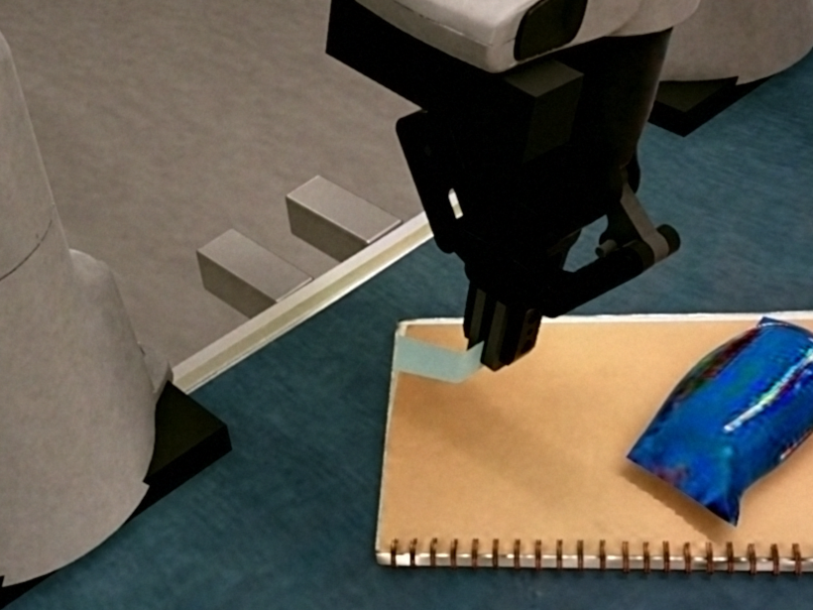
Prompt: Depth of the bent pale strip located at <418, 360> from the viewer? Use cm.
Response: about 63.1 centimeters

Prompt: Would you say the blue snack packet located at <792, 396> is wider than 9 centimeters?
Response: nope

